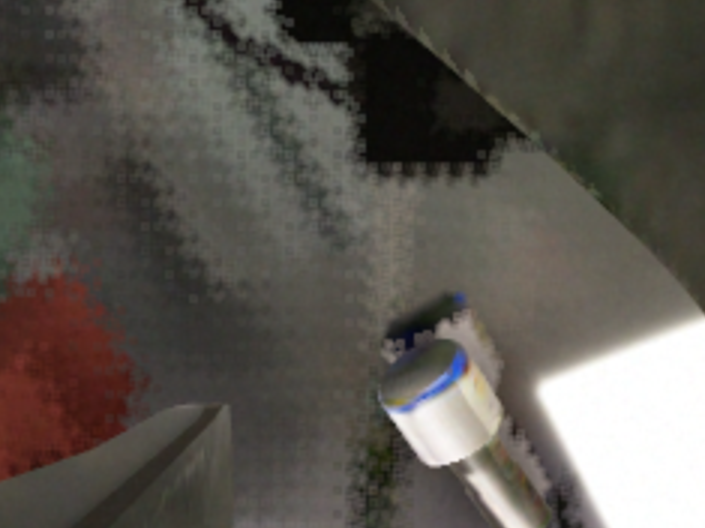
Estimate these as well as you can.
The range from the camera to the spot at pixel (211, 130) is 10.6 inches.
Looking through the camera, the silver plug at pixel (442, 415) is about 10.7 inches away.
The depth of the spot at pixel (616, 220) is 10.8 inches.
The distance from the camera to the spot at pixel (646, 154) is 10.4 inches.
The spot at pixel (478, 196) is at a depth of 10.7 inches.
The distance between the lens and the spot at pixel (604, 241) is 10.8 inches.
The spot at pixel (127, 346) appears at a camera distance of 11.3 inches.
